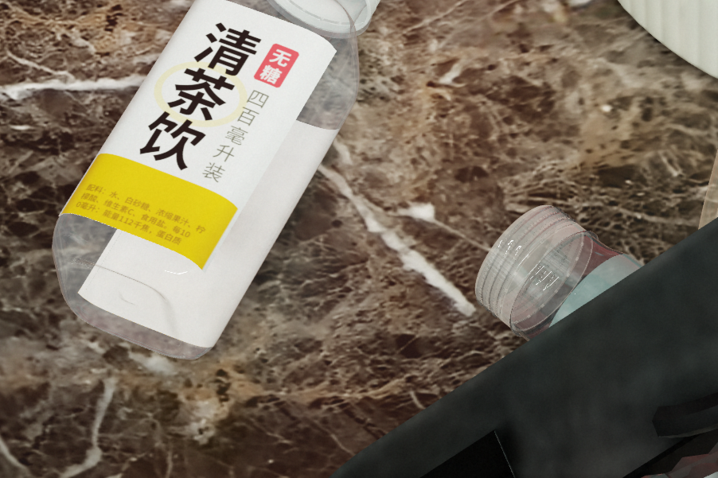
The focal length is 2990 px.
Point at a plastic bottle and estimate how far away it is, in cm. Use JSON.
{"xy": [262, 73], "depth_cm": 93.0}
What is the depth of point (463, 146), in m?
0.97
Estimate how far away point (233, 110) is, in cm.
92.3
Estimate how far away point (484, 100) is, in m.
0.98
